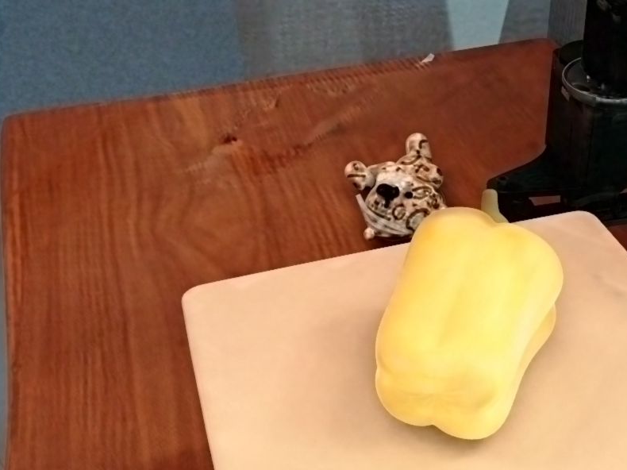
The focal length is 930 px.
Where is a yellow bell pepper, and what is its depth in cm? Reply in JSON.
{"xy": [489, 332], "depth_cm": 23.6}
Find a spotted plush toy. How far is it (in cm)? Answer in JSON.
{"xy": [413, 189], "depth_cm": 48.8}
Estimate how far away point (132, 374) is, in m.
0.429
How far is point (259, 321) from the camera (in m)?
0.299
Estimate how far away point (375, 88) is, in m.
0.644
